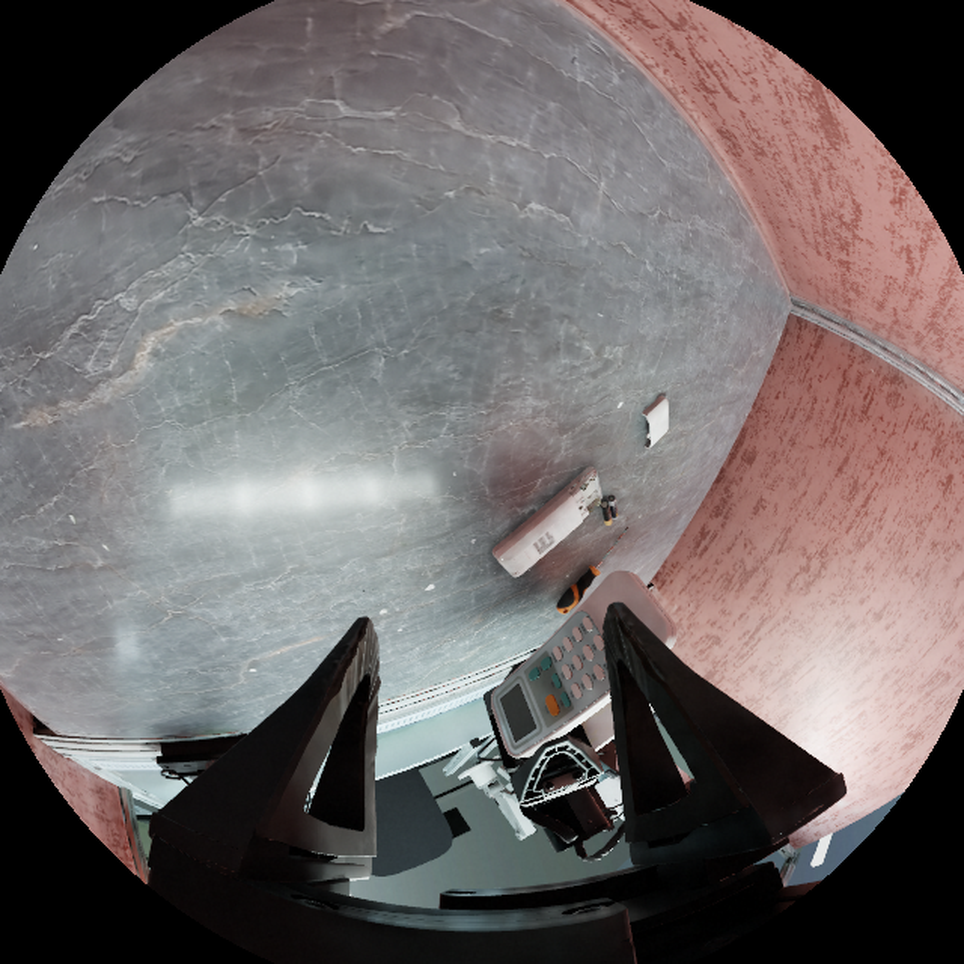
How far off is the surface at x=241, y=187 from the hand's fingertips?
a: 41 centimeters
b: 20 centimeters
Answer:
b
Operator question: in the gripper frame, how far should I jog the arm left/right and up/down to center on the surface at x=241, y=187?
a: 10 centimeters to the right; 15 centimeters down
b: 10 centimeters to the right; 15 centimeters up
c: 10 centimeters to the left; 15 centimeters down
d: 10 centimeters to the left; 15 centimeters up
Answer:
d
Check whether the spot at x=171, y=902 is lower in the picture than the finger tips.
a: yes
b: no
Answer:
a
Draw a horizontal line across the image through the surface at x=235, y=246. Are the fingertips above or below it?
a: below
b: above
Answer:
a
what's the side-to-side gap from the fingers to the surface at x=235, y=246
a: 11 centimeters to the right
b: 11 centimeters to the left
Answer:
b
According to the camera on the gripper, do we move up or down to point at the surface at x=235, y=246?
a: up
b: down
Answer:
a
